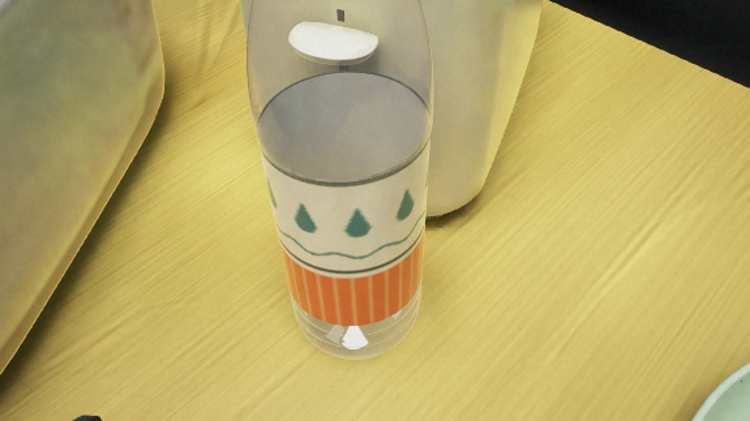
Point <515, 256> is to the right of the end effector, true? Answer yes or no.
Yes.
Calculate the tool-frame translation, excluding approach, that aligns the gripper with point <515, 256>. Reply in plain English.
Go 5.8 centimeters right and 8.6 centimeters down.
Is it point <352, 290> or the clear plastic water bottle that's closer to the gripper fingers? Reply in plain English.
The clear plastic water bottle — that one's closer.
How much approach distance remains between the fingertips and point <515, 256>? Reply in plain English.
22.7 centimeters forward.
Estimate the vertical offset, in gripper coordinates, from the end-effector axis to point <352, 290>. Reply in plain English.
Go 5.4 centimeters down.
